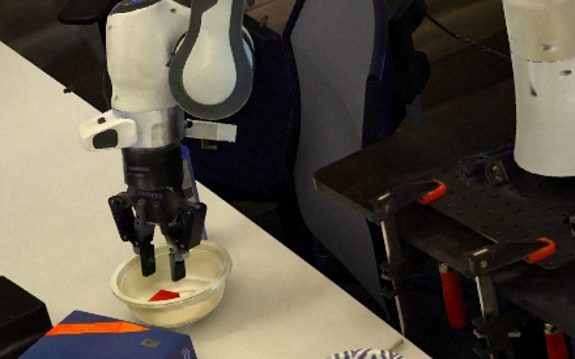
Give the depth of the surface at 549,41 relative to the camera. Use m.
Approx. 2.98 m
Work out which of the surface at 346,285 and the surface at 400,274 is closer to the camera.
The surface at 400,274
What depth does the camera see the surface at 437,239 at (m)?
Approx. 3.09 m
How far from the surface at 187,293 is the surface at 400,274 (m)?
Approx. 0.35 m
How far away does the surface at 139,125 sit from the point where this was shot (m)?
Approx. 3.21 m
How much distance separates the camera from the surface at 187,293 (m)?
Approx. 3.37 m
